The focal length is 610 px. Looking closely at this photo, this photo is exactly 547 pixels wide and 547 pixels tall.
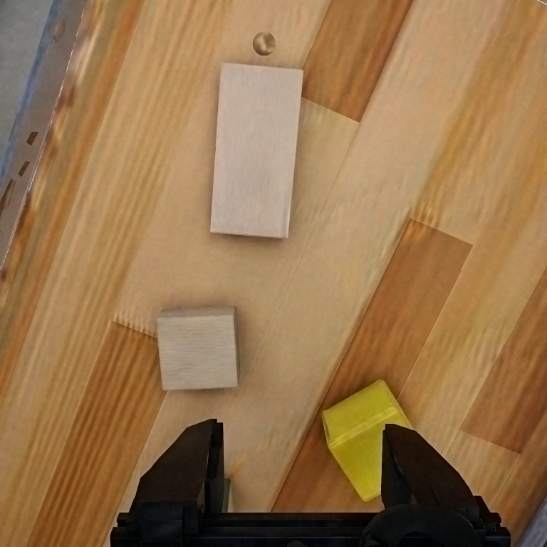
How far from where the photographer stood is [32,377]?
252mm

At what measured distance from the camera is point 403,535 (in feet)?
0.466

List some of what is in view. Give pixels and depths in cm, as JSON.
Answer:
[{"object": "natural wooden plank", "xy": [246, 139], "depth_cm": 21.7}, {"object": "natural wooden block", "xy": [213, 345], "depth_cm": 23.5}]

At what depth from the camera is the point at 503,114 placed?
231 mm

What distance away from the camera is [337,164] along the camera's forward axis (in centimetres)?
23.5

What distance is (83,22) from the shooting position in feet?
0.729

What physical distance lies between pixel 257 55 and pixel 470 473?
0.195 m

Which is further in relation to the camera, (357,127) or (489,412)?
(489,412)

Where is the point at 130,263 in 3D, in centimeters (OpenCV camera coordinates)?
(-5.7, -0.4, 24.2)

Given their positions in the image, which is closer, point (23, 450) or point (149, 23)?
point (149, 23)

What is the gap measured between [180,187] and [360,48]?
85 mm

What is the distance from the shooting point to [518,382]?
0.256 meters

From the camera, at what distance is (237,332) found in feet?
0.804

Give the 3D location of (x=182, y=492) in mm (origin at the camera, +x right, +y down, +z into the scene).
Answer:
(-23, 55, 154)

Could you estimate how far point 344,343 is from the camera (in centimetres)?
25.1

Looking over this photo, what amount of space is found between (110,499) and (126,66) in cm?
18.1

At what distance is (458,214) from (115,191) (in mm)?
134
